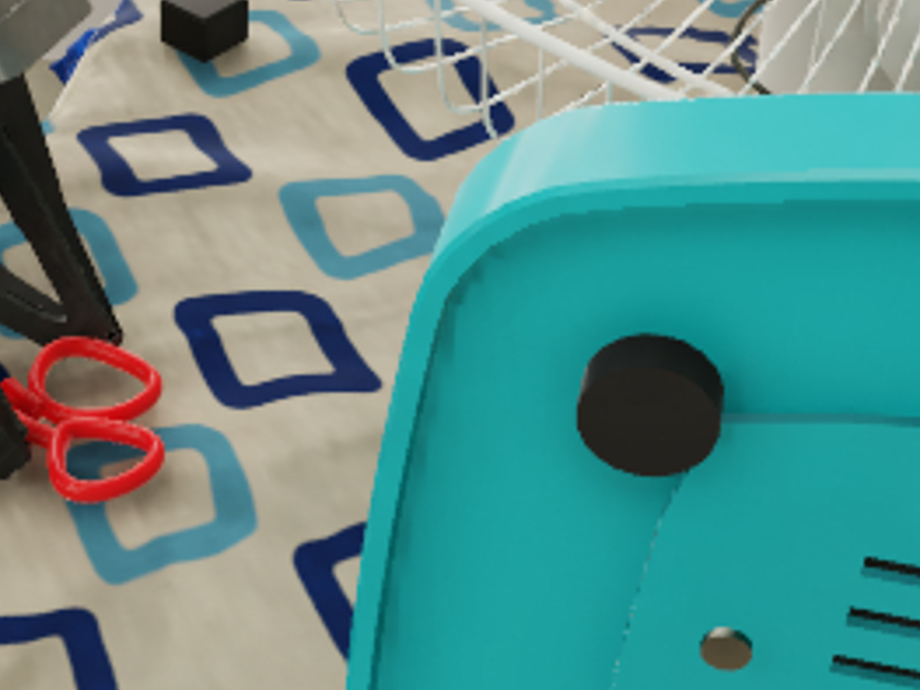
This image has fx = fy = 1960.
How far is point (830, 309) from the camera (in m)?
0.196
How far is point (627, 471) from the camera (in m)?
0.208
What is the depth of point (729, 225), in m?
0.192
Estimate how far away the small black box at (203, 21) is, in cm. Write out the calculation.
Actual size: about 2.8 cm
Edges: (161, 21), (247, 21)
Size in the image = 247 - 161 = 86 px
Distance from the camera = focal length * actual size / size in the image = 1960 * 2.8 / 86 = 63.8 cm
